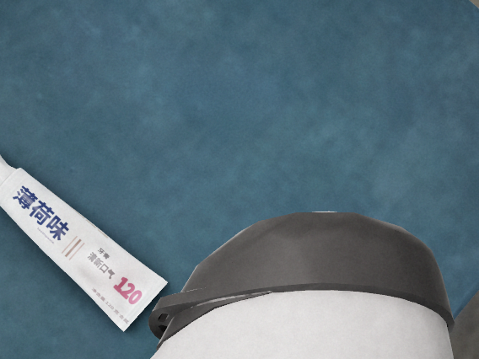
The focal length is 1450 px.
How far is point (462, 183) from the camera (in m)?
1.253
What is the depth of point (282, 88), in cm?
126.0
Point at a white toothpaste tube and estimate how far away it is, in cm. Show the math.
Location: (59, 228)
Edge pixels: (4, 180), (145, 307)
Span in the image = √((145 - 4)² + (307 - 180)²) = 190 px
True span ≈ 15.7 cm
Depth = focal length · true span / span in the image = 1450 · 15.7 / 190 = 119.8 cm
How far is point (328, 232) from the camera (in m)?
0.556
